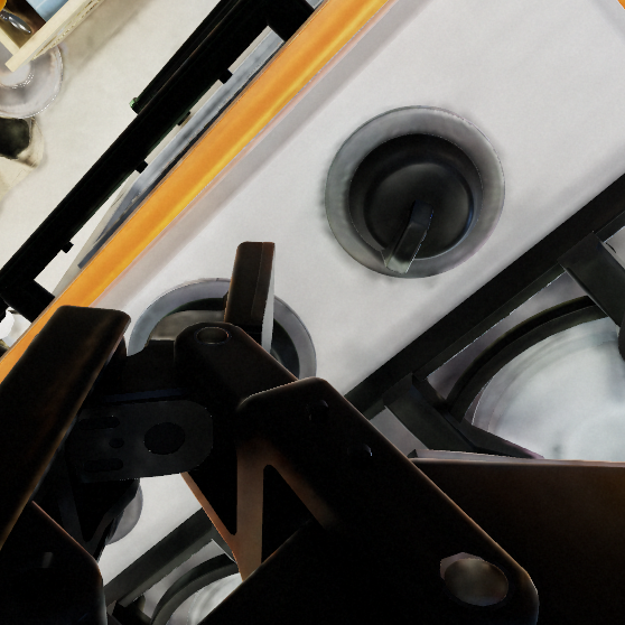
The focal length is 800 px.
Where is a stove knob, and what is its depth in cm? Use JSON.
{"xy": [389, 195], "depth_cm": 20.9}
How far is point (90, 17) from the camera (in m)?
0.764
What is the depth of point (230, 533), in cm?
11.5
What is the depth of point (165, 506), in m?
0.284
